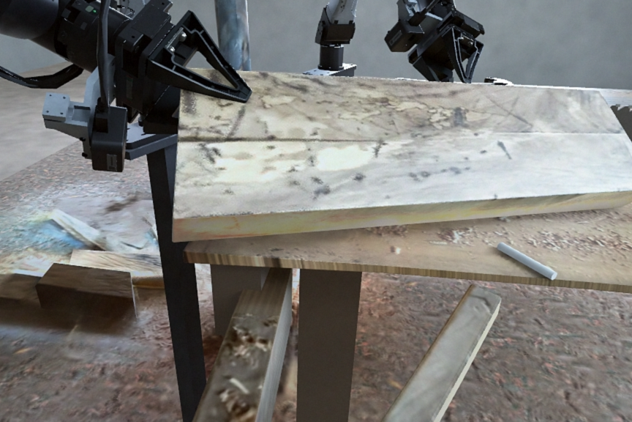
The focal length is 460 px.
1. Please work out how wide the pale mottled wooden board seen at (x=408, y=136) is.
143 mm
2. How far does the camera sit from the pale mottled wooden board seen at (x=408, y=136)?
431 mm
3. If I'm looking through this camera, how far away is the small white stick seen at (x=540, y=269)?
423 mm
